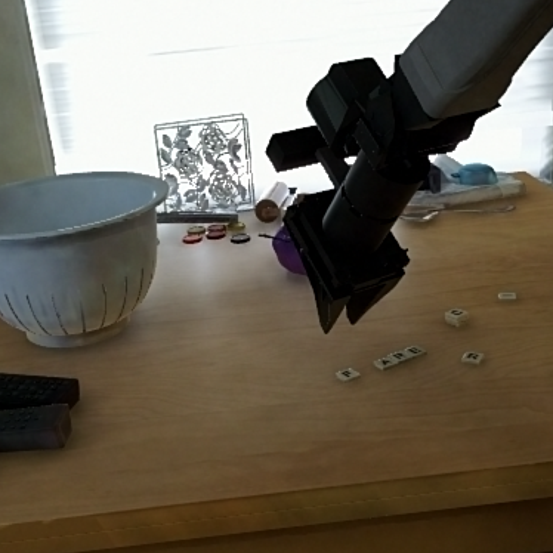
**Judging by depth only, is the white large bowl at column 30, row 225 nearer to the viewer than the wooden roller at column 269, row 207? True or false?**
True.

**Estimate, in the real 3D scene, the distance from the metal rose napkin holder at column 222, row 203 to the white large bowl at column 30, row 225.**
42.2cm.

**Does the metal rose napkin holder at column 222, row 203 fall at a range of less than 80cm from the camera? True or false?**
False.

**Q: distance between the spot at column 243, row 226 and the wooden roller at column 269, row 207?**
5.4cm.

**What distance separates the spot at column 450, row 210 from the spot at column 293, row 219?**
58.6cm.

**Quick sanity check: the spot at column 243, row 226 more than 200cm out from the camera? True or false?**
False.

